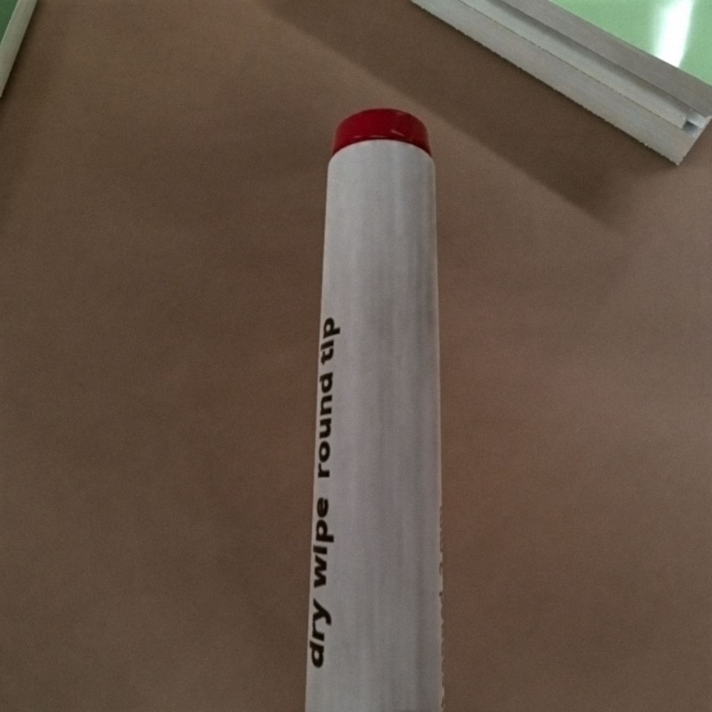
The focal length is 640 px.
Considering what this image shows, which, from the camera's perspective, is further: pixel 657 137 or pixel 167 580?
pixel 657 137

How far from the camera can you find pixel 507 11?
0.246 meters

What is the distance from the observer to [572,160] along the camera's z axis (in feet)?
0.836

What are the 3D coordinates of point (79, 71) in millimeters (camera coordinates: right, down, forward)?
(-116, -119, 269)

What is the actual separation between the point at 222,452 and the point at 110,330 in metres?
0.064

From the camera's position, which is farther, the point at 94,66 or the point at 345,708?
the point at 94,66

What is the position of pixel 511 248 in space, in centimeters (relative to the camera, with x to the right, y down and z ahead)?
(6.0, -4.1, 24.7)

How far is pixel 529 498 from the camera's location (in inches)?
8.85

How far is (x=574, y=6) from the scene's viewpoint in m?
0.220

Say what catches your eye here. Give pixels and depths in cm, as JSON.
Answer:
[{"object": "book", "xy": [531, 62], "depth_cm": 25.9}, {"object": "pen", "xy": [386, 393], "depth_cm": 7.2}]

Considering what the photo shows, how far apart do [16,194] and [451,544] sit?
0.707ft

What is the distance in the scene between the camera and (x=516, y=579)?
21.9cm

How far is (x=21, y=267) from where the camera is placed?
0.816 ft

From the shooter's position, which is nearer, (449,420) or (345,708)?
(345,708)

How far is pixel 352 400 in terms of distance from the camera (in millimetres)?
72

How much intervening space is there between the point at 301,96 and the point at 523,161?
94 mm

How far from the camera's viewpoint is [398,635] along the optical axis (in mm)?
66

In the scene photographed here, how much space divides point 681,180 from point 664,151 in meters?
0.013
